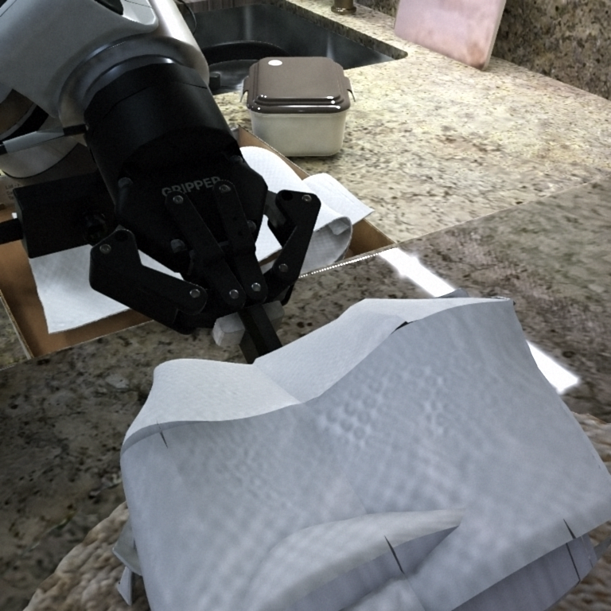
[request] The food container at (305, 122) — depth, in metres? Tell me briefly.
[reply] The camera is separated from the food container at (305, 122) by 0.938 m.
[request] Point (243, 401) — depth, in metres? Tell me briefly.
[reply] The camera is separated from point (243, 401) by 0.292 m.
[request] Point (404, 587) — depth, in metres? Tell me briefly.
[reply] The camera is separated from point (404, 587) by 0.220 m.
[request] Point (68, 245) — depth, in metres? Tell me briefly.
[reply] The camera is separated from point (68, 245) by 0.492 m.
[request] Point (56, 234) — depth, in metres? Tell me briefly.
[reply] The camera is separated from point (56, 234) by 0.482 m.
